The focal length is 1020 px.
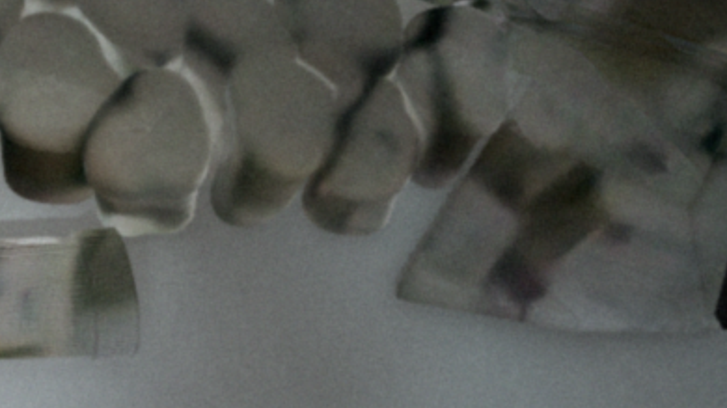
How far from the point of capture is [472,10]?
1.493 feet

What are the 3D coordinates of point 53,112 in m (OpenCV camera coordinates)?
(-0.118, -0.035, 0.390)

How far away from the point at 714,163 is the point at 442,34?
17.0 centimetres

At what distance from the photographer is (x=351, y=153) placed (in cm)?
41.2

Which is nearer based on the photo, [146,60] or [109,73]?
[109,73]

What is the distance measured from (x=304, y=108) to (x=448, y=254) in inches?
3.88

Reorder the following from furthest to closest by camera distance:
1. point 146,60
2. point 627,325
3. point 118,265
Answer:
point 627,325 > point 146,60 > point 118,265

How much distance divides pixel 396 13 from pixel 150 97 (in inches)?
4.56

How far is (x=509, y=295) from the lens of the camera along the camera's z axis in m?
0.459

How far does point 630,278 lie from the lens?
47.7 centimetres

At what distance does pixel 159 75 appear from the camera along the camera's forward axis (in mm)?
405

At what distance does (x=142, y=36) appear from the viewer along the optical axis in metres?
0.417

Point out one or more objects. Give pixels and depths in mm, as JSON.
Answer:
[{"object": "translucent bag", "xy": [496, 256], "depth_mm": 467}]

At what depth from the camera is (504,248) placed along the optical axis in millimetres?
469

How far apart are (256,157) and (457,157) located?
0.349 feet

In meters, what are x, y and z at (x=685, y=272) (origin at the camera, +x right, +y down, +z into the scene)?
(0.152, 0.033, 0.486)

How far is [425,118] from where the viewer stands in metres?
0.453

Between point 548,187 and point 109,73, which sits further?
point 548,187
